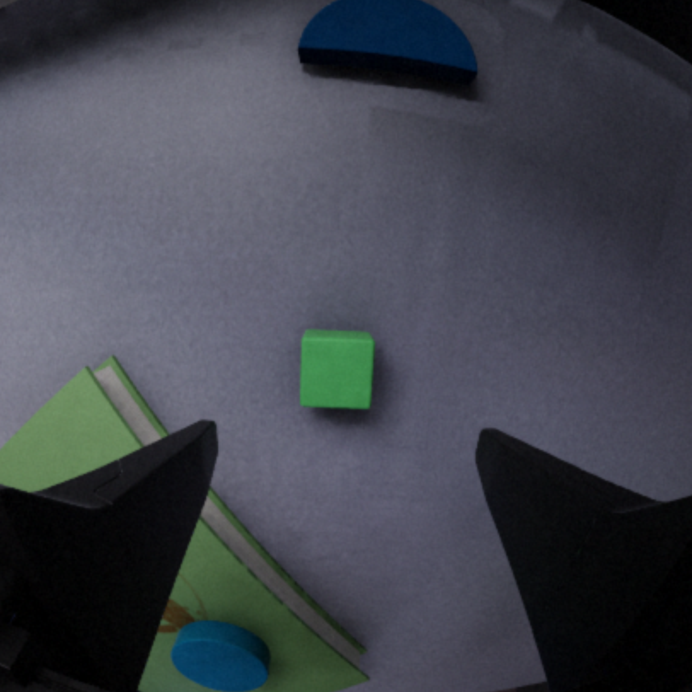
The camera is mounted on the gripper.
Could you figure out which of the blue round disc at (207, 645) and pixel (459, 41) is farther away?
The blue round disc at (207, 645)

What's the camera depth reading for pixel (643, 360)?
17.2 cm

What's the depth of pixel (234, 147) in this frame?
14.8 cm

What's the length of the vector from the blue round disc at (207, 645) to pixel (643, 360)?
26.6 cm

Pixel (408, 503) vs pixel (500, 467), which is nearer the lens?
Pixel (500, 467)

